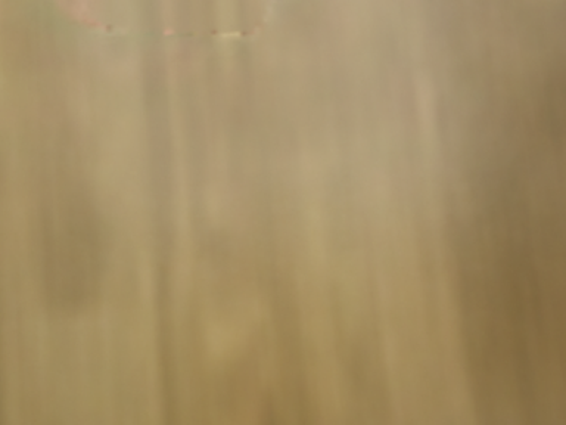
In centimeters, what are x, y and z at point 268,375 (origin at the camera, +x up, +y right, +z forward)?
(-2.9, -0.2, 19.8)

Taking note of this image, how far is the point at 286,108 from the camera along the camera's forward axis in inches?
8.17

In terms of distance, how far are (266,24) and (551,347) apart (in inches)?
3.14

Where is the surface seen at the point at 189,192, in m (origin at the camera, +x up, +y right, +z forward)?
(0.004, -0.017, 0.205)

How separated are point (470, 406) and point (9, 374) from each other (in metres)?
0.08

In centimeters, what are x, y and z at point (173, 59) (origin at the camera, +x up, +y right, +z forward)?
(2.9, -2.1, 21.0)

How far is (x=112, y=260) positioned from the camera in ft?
0.67

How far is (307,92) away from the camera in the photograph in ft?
0.68

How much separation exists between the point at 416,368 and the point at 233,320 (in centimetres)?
3.4

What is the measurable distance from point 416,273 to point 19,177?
0.07 m

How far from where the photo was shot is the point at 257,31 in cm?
21.1

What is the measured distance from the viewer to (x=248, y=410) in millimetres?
197

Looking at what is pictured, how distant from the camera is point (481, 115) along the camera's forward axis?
206 mm

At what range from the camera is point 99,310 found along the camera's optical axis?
20.1 centimetres

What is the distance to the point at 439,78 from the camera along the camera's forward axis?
20.8 cm

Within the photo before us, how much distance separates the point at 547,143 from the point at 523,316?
32 mm

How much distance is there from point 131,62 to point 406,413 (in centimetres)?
8.2

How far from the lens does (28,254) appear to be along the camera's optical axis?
8.01 inches
